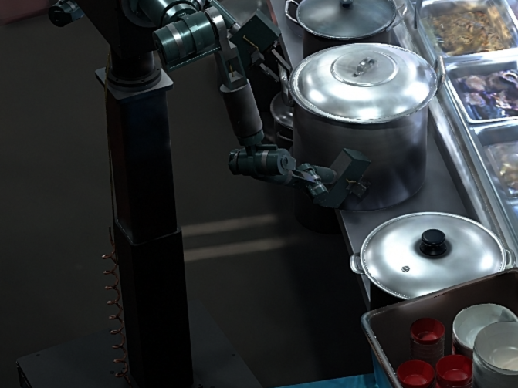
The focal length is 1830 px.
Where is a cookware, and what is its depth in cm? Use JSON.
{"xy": [326, 11], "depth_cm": 515.4}
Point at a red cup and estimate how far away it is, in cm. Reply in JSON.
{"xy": [428, 333], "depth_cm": 408.5}
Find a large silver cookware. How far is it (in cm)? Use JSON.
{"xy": [401, 92], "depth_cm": 461.7}
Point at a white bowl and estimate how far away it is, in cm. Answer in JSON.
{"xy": [498, 350], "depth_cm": 388.4}
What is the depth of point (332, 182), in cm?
453.3
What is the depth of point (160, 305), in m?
4.758
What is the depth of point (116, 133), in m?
4.469
